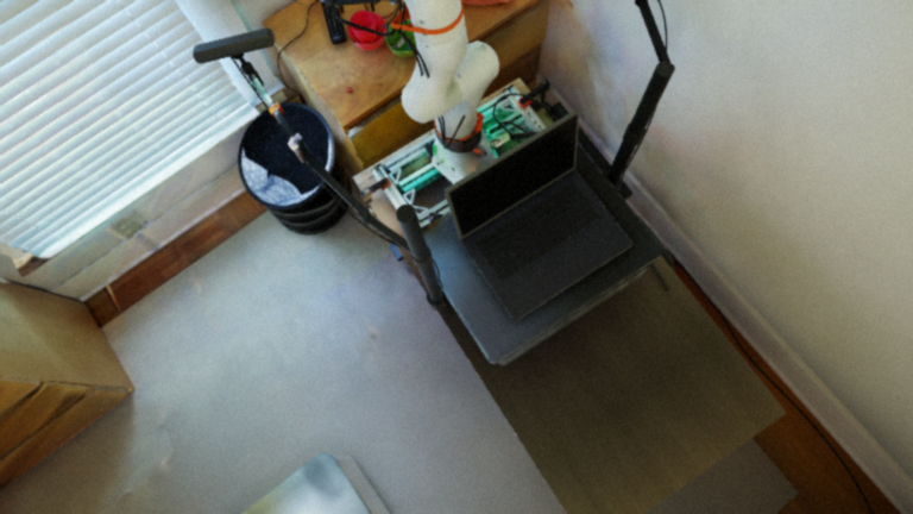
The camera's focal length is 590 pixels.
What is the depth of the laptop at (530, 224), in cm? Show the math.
Actual span: about 35.2 cm
Endpoints: (472, 260), (590, 188)
Span in pixels = sqrt((590 - 472)^2 + (260 - 188)^2) = 138 px
Distance = focal length * actual span / span in pixels = 590 * 35.2 / 138 = 150.5 cm
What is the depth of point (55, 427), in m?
2.127
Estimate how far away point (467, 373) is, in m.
2.306
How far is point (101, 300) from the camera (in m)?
2.478
